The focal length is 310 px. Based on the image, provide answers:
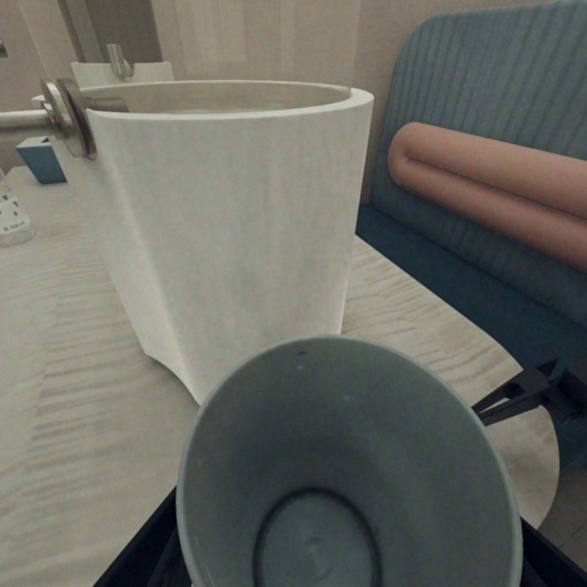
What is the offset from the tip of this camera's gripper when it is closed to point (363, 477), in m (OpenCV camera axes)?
(0.021, 0.023, 0.036)

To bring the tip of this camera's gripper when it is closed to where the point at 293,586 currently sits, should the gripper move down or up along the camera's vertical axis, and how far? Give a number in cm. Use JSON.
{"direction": "down", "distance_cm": 6.6}

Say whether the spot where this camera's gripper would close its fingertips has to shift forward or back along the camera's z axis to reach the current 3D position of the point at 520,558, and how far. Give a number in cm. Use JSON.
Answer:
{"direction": "back", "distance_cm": 4.6}

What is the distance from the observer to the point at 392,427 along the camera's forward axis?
110 mm

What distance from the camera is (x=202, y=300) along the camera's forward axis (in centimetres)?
18.1

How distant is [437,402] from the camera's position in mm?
89

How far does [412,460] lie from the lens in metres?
0.11

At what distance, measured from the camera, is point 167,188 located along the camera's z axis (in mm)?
140

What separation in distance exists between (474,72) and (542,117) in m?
0.26

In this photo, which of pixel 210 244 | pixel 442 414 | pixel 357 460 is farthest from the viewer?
pixel 210 244

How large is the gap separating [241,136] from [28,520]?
290 millimetres

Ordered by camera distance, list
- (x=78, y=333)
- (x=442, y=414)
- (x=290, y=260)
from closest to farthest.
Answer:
1. (x=442, y=414)
2. (x=290, y=260)
3. (x=78, y=333)

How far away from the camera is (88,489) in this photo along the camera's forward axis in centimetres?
22.8

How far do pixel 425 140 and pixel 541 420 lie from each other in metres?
1.07

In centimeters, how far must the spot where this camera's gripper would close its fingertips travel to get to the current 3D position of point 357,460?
3.9

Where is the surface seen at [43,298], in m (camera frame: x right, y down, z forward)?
(-0.329, 0.006, 0.403)

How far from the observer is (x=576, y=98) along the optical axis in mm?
717

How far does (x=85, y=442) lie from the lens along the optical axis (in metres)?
0.26

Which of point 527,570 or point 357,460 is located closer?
point 527,570

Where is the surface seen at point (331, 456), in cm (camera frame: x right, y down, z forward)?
(1.8, 7.5, 14.1)

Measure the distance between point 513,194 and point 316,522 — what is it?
1.05m

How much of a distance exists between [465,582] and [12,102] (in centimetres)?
118.4

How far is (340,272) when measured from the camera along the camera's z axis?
0.23 metres

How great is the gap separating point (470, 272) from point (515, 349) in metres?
0.34

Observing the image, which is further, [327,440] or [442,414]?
[327,440]

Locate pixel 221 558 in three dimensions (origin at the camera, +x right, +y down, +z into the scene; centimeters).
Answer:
(-1.9, 7.1, 8.2)
